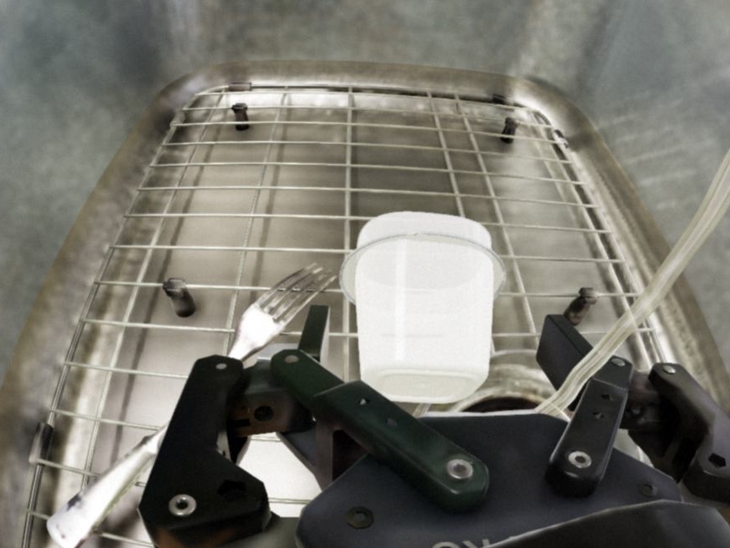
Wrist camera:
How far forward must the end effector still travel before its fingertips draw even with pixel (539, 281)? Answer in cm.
9.4
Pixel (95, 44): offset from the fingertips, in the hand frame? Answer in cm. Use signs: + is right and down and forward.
-21.0, -14.6, +10.3
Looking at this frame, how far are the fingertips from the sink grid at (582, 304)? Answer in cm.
11.6
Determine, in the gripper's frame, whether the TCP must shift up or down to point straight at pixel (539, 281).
down
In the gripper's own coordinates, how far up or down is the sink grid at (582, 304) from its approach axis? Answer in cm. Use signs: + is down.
+2.0
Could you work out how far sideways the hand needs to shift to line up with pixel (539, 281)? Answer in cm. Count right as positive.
+8.8
